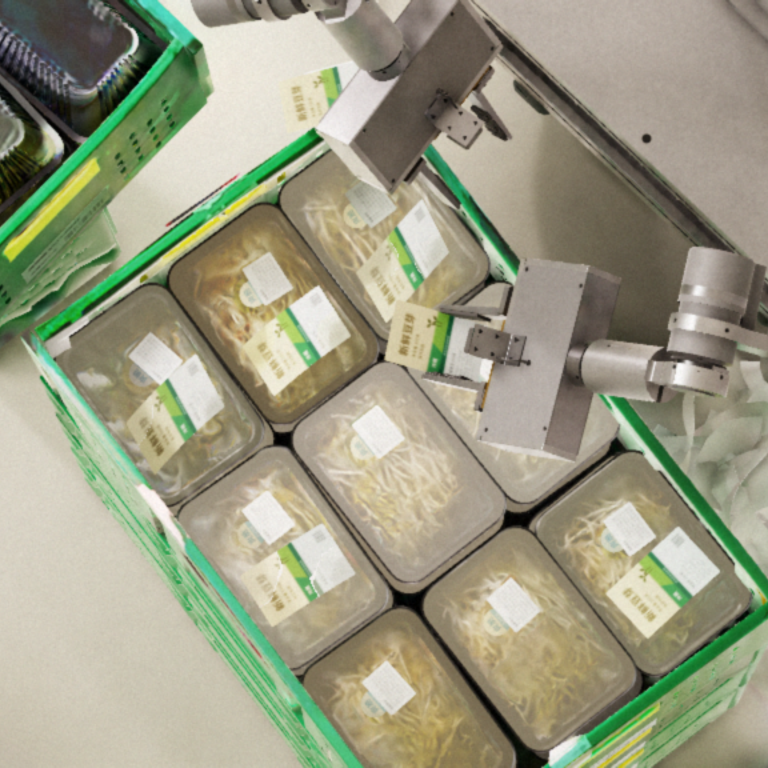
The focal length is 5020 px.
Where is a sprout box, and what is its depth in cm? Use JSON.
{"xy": [242, 266], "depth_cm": 456.2}
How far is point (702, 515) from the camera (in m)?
4.444
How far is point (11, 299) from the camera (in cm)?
465.8
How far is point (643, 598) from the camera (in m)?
4.510
